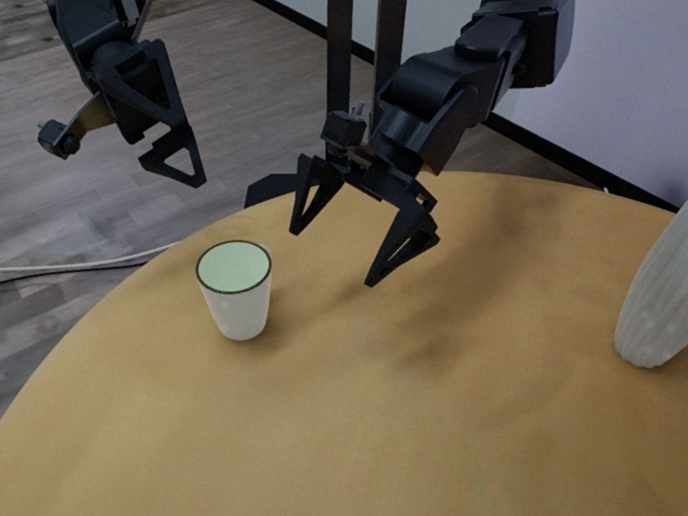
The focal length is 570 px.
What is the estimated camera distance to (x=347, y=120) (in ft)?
1.49

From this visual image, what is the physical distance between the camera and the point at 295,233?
58.0 centimetres

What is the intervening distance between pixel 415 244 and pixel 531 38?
29.9cm

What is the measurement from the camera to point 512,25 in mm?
626

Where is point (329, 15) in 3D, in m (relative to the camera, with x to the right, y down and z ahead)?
(-0.027, -0.437, 1.035)

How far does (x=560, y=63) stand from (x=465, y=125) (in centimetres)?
25.4

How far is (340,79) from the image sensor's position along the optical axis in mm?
1120

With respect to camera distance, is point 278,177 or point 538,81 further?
point 278,177

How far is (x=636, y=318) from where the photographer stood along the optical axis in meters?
0.58

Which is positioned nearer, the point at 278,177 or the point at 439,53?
the point at 439,53

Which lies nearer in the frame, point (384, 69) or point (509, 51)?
point (509, 51)

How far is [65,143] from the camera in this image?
1.722 ft

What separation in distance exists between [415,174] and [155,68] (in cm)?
25.7

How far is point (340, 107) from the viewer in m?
1.16

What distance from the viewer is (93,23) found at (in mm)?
550

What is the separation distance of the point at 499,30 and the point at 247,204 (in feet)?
3.50

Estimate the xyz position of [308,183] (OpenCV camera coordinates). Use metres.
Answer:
(-0.035, -0.073, 0.559)
